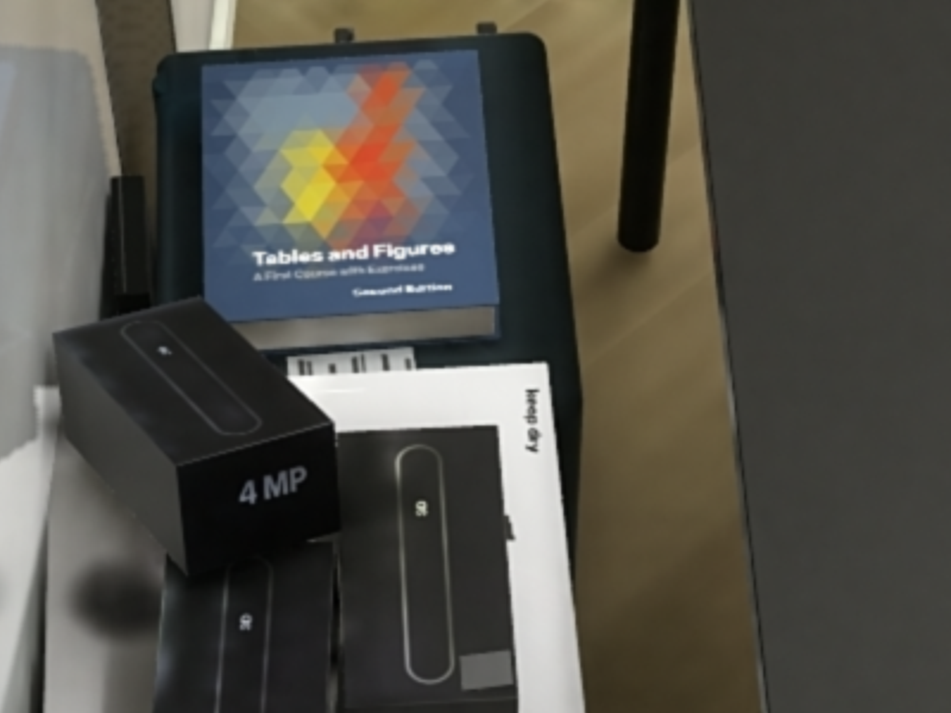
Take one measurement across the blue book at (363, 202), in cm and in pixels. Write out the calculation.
Actual span ≈ 20.2 cm
Opposite edges: (202, 212), (489, 195)
Span in the image = √((489 − 202)² + (212 − 195)²) = 288 px
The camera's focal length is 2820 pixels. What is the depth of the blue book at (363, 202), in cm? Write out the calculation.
Distance = focal length × actual span / span in the image = 2820 × 20.2 / 288 = 197.8 cm
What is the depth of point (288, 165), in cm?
200.8
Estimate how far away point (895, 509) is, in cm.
156.9
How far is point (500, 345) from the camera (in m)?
1.981
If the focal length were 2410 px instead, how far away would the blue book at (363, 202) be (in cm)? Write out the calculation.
Distance = focal length × actual span / span in the image = 2410 × 20.2 / 288 = 169.0 cm
